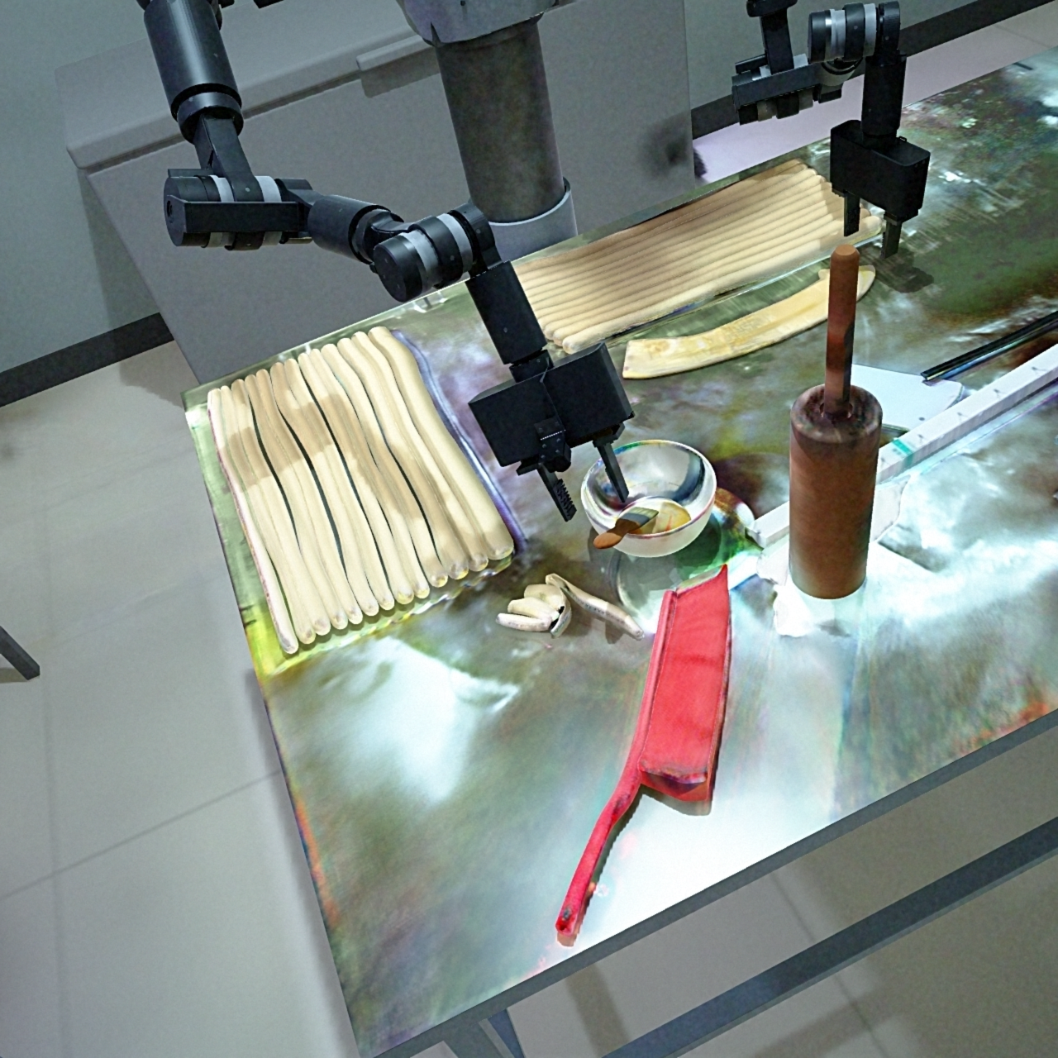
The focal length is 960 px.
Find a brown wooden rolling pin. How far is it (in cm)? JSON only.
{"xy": [819, 496], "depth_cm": 91.2}
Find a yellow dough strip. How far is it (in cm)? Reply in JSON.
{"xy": [773, 326], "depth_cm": 134.0}
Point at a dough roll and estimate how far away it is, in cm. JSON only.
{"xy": [768, 183], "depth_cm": 156.4}
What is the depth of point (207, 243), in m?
1.082
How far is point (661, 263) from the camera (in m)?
1.465
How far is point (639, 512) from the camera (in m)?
1.101
